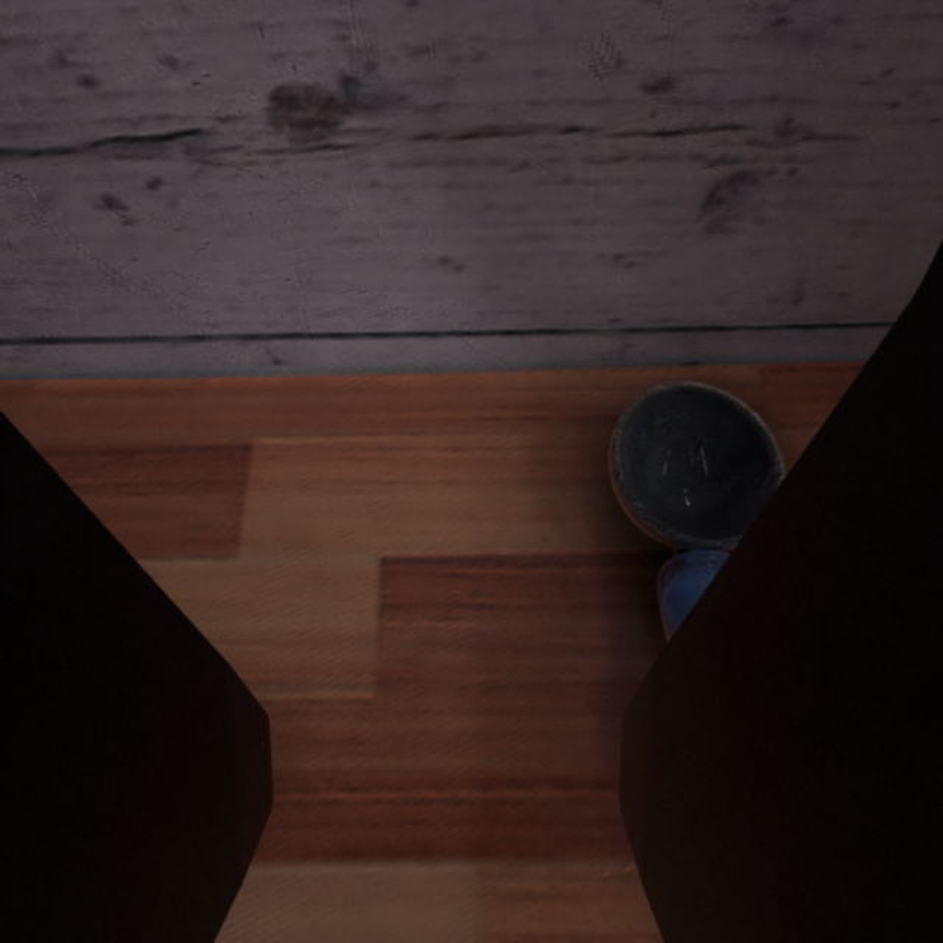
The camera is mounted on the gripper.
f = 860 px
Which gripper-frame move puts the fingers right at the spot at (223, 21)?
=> 0.035 m left, 0.094 m up and 0.049 m forward
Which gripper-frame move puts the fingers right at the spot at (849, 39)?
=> 0.062 m right, 0.093 m up and 0.054 m forward
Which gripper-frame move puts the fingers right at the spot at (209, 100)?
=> 0.041 m left, 0.085 m up and 0.060 m forward
